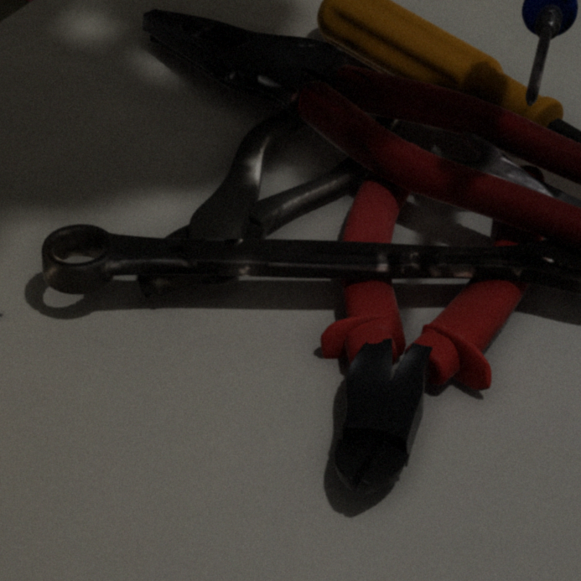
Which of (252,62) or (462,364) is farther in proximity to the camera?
(252,62)

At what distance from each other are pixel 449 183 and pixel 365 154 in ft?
0.104

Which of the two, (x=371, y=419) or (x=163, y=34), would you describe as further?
(x=163, y=34)

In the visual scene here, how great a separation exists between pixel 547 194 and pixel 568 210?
0.029 metres

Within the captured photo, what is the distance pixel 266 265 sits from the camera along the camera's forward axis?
0.545 metres

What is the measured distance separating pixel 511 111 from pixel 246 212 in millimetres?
92

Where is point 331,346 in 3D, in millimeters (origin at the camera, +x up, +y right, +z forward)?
(-16, 11, 541)

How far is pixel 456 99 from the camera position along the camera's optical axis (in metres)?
0.609

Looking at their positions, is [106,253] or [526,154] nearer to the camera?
[106,253]

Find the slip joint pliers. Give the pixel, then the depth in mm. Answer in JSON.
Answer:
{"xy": [242, 187], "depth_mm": 588}

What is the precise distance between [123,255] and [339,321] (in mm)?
63

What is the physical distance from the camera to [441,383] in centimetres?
53.0

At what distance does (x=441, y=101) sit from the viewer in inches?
23.99

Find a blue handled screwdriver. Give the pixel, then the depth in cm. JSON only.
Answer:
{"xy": [544, 12], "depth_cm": 50.9}

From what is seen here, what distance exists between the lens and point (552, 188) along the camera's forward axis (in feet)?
1.924

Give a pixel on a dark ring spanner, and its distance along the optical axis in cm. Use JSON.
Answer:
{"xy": [408, 258], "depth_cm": 55.1}

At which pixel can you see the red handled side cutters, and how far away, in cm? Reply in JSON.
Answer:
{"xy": [374, 421], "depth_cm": 50.6}

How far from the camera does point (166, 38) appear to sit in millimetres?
648

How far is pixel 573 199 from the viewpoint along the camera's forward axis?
58.4 cm

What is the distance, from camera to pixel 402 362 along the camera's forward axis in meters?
0.524

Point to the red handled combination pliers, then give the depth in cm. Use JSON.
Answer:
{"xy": [265, 67], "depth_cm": 62.5}

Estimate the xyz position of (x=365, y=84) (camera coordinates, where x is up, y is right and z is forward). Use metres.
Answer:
(0.066, 0.024, 0.617)
